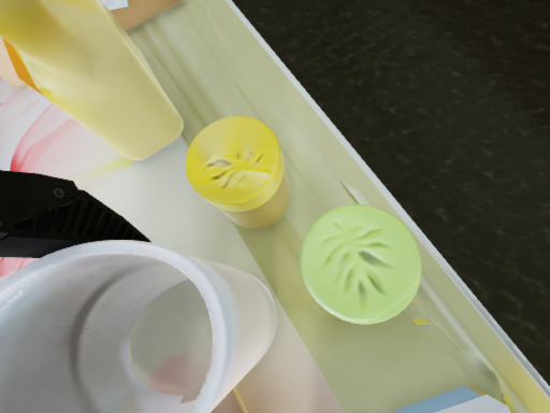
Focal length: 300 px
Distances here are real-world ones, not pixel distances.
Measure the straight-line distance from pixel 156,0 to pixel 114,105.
About 0.193 m, straight-line.
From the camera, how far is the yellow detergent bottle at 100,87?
I'd say 0.206 m.
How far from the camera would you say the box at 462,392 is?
0.196 m or so.
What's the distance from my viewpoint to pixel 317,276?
Approximately 0.165 m.
